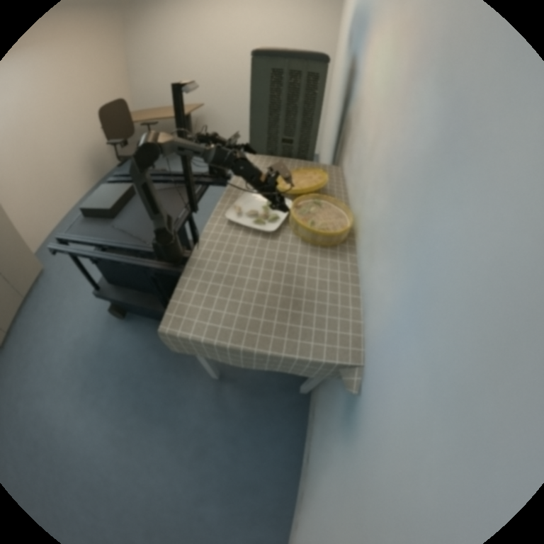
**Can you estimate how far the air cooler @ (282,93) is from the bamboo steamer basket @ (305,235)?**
The bamboo steamer basket @ (305,235) and the air cooler @ (282,93) sit about 0.920 m from each other.

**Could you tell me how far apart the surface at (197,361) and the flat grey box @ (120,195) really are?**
The straight-line distance between the surface at (197,361) and the flat grey box @ (120,195) is 1.042 m.

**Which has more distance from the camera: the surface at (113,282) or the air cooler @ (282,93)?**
Of the two, the air cooler @ (282,93) and the surface at (113,282), the farther is the surface at (113,282).

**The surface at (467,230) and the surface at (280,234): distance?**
The vector from the surface at (467,230) to the surface at (280,234) has a length of 0.724 m.

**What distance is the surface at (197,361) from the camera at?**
The surface at (197,361) appears at a camera distance of 1.324 m.

